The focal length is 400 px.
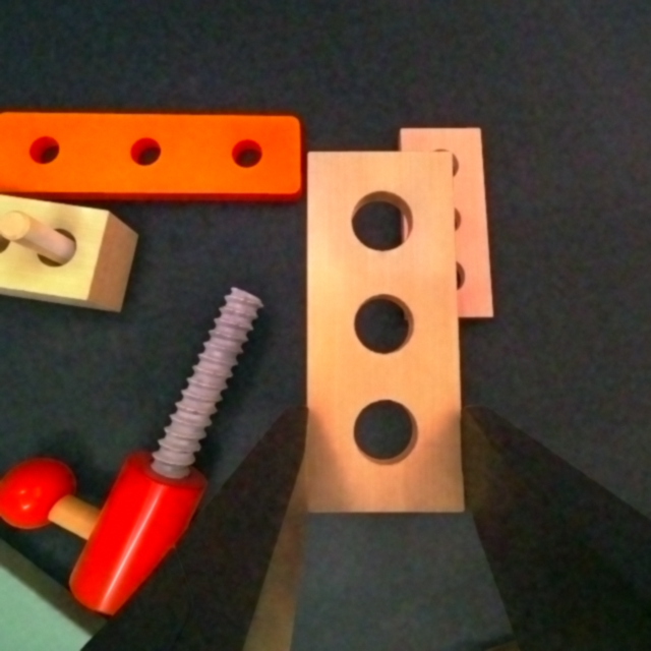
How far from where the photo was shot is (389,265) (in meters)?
0.079

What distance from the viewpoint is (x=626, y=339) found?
14.0 cm

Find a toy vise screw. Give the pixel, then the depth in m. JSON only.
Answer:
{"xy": [137, 524], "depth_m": 0.108}

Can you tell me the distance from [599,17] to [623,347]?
0.430ft

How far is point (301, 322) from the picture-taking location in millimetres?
141

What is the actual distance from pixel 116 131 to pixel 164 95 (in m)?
0.025

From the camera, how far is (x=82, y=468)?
0.440 feet

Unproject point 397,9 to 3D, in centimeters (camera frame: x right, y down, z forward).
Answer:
(2.9, -12.6, 16.0)

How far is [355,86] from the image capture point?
0.155m

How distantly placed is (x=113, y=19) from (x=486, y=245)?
170mm

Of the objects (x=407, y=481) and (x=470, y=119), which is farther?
(x=470, y=119)

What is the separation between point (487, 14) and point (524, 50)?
0.068 ft

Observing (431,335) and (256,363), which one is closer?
(431,335)

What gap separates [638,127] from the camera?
0.500ft

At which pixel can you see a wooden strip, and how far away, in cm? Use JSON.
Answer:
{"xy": [94, 162], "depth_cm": 14.4}

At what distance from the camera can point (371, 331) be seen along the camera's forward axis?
0.462 feet

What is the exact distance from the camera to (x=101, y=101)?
15.5 cm

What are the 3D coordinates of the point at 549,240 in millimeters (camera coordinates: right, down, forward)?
(81, -31, 146)

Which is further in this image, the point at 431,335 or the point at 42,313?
the point at 42,313
